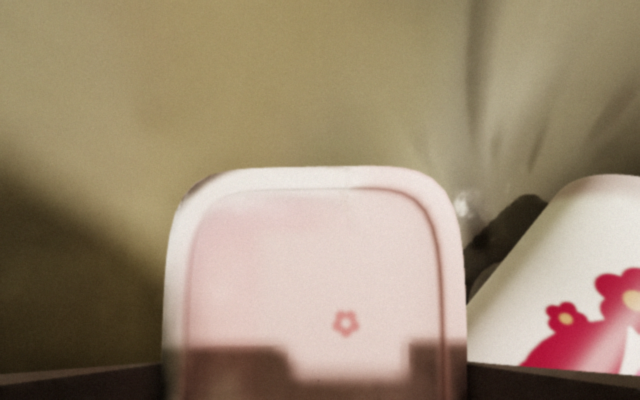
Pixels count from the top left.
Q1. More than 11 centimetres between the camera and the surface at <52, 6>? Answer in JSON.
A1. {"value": false}

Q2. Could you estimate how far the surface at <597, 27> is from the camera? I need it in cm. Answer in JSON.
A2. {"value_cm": 14.5}

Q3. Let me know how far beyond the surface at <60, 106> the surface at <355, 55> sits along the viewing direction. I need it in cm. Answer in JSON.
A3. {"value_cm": 5.2}

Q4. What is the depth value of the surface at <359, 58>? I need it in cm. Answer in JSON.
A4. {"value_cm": 13.0}

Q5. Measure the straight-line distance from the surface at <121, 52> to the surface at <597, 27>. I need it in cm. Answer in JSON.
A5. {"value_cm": 19.8}

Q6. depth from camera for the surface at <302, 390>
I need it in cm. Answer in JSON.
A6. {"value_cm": 7.3}

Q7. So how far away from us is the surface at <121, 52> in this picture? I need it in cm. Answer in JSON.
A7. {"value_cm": 8.2}

